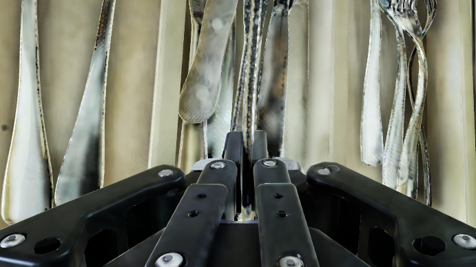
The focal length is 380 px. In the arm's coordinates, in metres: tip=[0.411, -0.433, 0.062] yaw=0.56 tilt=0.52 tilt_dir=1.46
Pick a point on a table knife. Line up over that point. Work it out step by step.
Table knife: at (297, 31)
Going straight down, the gripper lands at: (230, 148)
Gap right in the image ≈ 0.040 m
Gap up in the image ≈ 0.072 m
Image right, in the arm's axes = (cos(yaw), sin(yaw)) = (cos(0.56), sin(0.56)) = (0.847, 0.531)
Image up, in the arm's axes = (-sin(yaw), cos(yaw)) = (-0.531, 0.847)
Move = gap right × image right + gap up × image up = 0.040 × (0.847, 0.531) + 0.072 × (-0.531, 0.847) = (-0.004, 0.082) m
New position = tip + move = (0.411, -0.433) + (-0.004, 0.082) = (0.407, -0.351) m
Length of the move = √((-0.004)² + 0.082²) = 0.082 m
Lined up to begin with (within 0.02 m)? 0.082 ≥ 0.02, so no
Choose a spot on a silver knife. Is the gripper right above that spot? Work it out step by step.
Silver knife: at (209, 67)
Going straight down, the gripper lands at: (230, 148)
Gap right in the image ≈ -0.016 m
Gap up in the image ≈ 0.043 m
Image right, in the arm's axes = (cos(yaw), sin(yaw)) = (cos(0.56), sin(0.56)) = (0.847, 0.531)
Image up, in the arm's axes = (-sin(yaw), cos(yaw)) = (-0.531, 0.847)
Move = gap right × image right + gap up × image up = -0.016 × (0.847, 0.531) + 0.043 × (-0.531, 0.847) = (-0.036, 0.028) m
New position = tip + move = (0.411, -0.433) + (-0.036, 0.028) = (0.375, -0.405) m
Length of the move = √((-0.036)² + 0.028²) = 0.046 m
Lined up (within 0.02 m)? 0.046 ≥ 0.02, so no
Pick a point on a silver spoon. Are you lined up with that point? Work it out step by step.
Silver spoon: at (87, 127)
Going straight down, the gripper lands at: (230, 148)
Gap right in the image ≈ -0.074 m
Gap up in the image ≈ 0.011 m
Image right, in the arm's axes = (cos(yaw), sin(yaw)) = (cos(0.56), sin(0.56)) = (0.847, 0.531)
Image up, in the arm's axes = (-sin(yaw), cos(yaw)) = (-0.531, 0.847)
Move = gap right × image right + gap up × image up = -0.074 × (0.847, 0.531) + 0.011 × (-0.531, 0.847) = (-0.069, -0.030) m
New position = tip + move = (0.411, -0.433) + (-0.069, -0.030) = (0.342, -0.463) m
Length of the move = √((-0.069)² + (-0.030)²) = 0.075 m
Lined up (within 0.02 m)? 0.075 ≥ 0.02, so no
